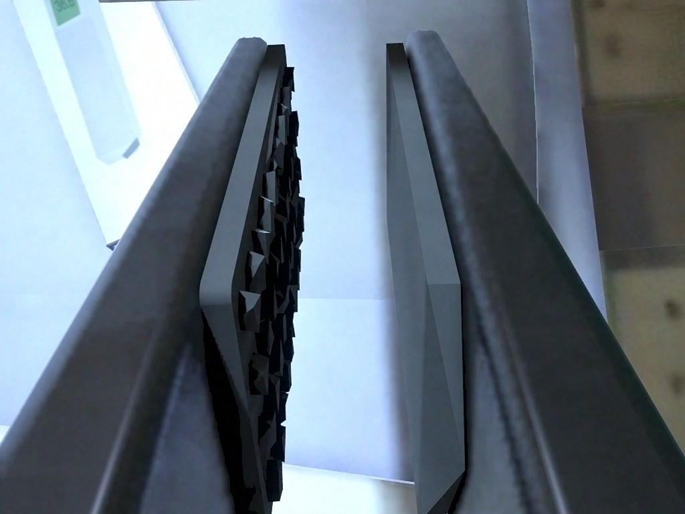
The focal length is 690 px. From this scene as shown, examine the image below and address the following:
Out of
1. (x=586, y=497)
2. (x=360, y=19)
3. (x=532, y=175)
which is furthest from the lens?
(x=360, y=19)

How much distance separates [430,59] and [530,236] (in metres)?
0.04

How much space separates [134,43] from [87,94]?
0.02 m

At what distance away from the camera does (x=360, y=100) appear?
276 mm

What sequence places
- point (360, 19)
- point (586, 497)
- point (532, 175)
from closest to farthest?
1. point (586, 497)
2. point (532, 175)
3. point (360, 19)

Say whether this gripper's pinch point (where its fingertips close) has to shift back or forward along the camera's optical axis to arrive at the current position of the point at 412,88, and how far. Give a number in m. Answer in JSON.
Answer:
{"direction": "back", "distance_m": 0.020}

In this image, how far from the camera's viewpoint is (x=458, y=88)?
2.60 inches

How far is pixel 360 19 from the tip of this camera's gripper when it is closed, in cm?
21.2

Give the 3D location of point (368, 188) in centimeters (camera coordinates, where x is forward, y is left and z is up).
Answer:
(26.7, -1.0, 2.6)

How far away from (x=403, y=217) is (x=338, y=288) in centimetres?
20.1

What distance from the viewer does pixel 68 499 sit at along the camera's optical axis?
0.096ft

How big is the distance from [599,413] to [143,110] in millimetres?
220

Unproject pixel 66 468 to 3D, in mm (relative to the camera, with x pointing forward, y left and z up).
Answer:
(30, 12, -9)

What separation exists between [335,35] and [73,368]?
267 millimetres

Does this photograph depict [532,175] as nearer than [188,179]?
No

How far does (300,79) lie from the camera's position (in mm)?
281

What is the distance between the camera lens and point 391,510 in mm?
200

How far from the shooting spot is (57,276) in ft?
0.88

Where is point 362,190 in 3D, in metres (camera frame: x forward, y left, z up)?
(0.267, -0.008, 0.026)

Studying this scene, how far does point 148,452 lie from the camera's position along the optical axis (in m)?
0.03

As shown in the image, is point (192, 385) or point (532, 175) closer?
point (192, 385)

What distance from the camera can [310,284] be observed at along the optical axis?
0.862ft

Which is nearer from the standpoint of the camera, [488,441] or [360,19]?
[488,441]

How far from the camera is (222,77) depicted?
7.1cm

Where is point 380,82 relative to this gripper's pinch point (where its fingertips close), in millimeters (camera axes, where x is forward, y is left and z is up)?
(187, -15, 54)

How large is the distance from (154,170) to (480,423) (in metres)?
0.20

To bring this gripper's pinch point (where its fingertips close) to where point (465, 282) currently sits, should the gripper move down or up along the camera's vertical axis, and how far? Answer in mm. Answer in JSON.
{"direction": "down", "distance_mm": 17}
